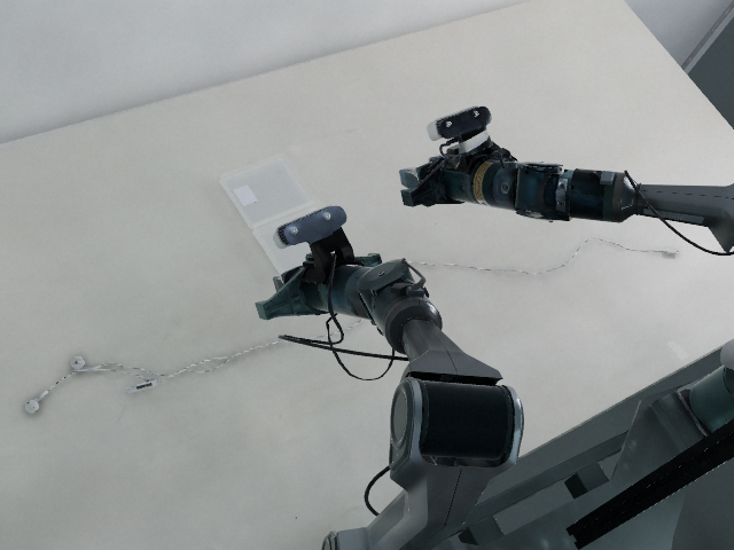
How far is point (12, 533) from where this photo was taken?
107.1cm

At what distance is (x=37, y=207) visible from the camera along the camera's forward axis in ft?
4.216

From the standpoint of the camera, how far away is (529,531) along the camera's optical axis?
121.9 cm

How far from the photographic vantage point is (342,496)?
3.922 feet

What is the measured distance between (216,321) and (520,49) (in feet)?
2.565

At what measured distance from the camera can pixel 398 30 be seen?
162.0 centimetres

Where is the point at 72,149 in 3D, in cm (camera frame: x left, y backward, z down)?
(40.9, -134.7, -17.4)

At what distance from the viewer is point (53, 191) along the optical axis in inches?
51.34

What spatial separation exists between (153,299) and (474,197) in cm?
43.6

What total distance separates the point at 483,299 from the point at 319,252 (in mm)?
403

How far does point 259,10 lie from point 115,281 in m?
0.438

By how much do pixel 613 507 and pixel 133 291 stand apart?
0.655 meters

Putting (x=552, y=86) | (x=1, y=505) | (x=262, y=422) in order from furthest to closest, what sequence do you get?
(x=552, y=86), (x=262, y=422), (x=1, y=505)

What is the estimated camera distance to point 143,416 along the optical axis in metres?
1.179

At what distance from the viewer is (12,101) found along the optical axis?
126.2 cm

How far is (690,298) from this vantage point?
4.968 ft

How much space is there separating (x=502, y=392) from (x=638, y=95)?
1.095 meters

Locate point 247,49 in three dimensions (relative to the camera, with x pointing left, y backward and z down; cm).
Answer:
(17.8, -144.0, -33.5)

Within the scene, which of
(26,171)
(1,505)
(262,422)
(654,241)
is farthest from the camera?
(654,241)

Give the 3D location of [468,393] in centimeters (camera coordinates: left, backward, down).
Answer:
(-8.1, -77.0, 9.4)

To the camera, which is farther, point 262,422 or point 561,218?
point 262,422

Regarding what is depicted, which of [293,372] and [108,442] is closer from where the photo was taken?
[108,442]

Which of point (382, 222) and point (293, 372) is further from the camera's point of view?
point (382, 222)
